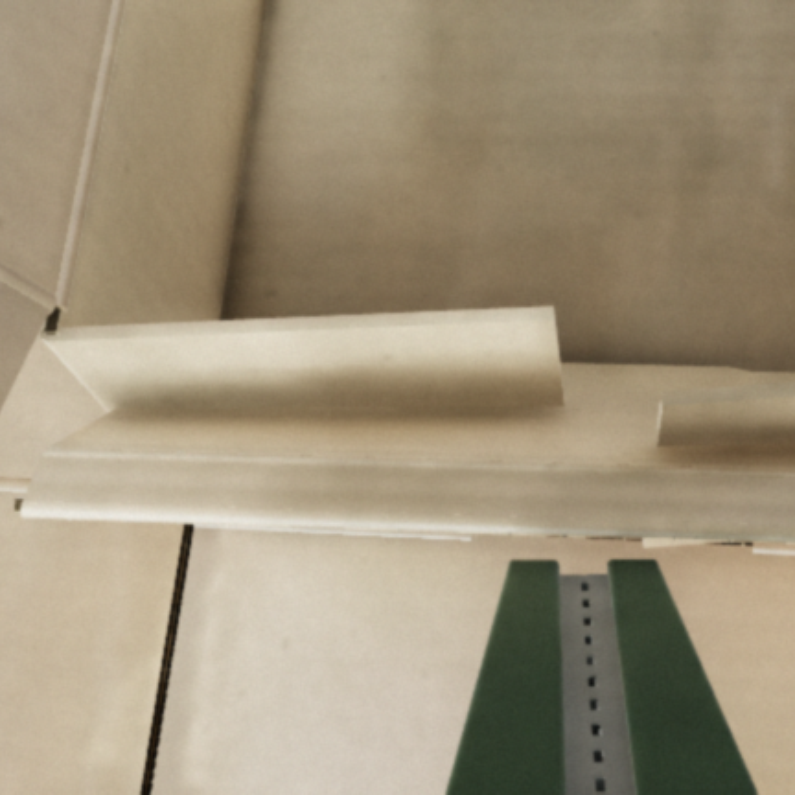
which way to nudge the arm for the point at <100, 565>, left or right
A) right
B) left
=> B) left
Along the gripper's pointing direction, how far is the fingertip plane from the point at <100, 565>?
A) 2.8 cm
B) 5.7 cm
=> B) 5.7 cm
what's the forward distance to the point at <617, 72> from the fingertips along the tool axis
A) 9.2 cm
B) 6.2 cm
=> A) 9.2 cm
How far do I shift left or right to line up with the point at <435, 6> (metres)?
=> Left: 0.020 m
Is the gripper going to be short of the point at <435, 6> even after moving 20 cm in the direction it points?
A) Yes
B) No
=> B) No
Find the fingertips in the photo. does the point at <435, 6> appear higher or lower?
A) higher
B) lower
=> A) higher
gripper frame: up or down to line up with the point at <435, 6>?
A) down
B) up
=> B) up
